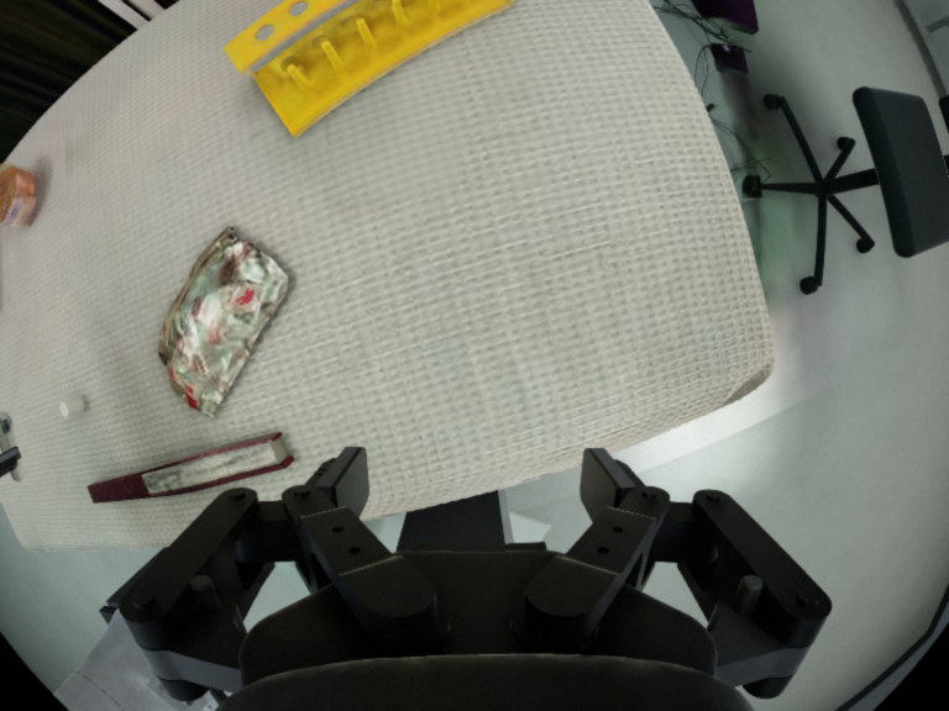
Q: What's the approach distance from the fingertips to the packet? Tell me briefly.
A: Close to 155 mm.
Q: What's the lateral misalignment of the packet relative to the jaws? Tell me briefly.
A: 221 mm to the left.
Q: Across and up/down, how far is the yellow test tube rack @ x=333, y=66 from where the TCP is pointing? Answer in a sentence.
A: Shift it 122 mm to the left and 273 mm up.
Q: In which direction and by how much should the end effector translate sideways to align with the spot at pixel x=307, y=115? Tell me briefly.
A: For the spot at pixel x=307, y=115: 141 mm to the left.
Q: Which side would I find the spot at pixel x=446, y=532 on relative to my fingers, left or right? Tell me briefly.
A: left
Q: The yellow test tube rack @ x=333, y=66: still ahead of the fingertips after they advance 70 mm in the direction they face? Write 1 for yes and 0 for no.
A: 1
Q: Estimate the distance between the fingertips and the spot at pixel x=619, y=230. Answer in a sentence.
A: Distance is 249 mm.
Q: Ignoring left-right and up-down, how far ahead of the fingers along the approach axis is the spot at pixel x=446, y=532? Tell me briefly.
A: About 317 mm along the axis.
